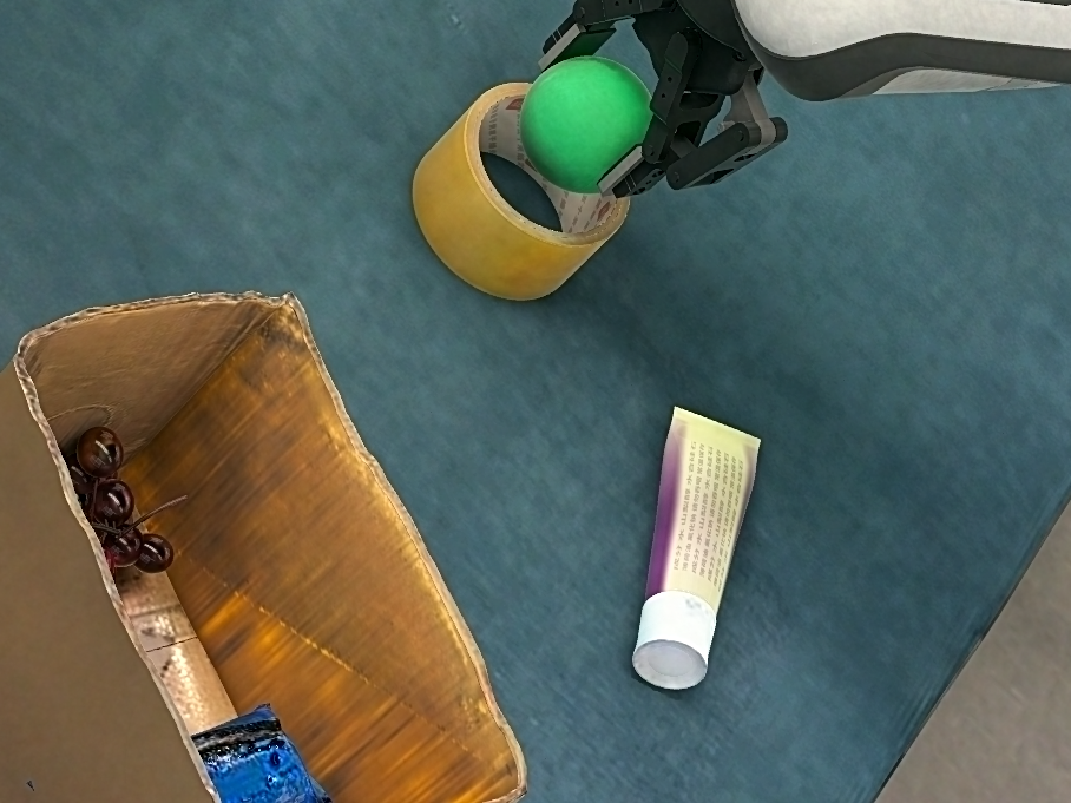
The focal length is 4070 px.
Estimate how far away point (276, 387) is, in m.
1.660
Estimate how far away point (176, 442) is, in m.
1.717
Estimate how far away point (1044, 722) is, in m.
3.046
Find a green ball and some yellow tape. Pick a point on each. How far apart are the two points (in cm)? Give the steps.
Green ball: pixel (570, 105), depth ≈ 185.6 cm
Yellow tape: pixel (494, 230), depth ≈ 189.8 cm
Difference in the image plane ≈ 6.8 cm
Depth difference = 189.8 - 185.6 = 4.2 cm
Total distance = √(difference in the image plane² + depth difference²) = √(6.8² + 4.2²) = 8.0 cm
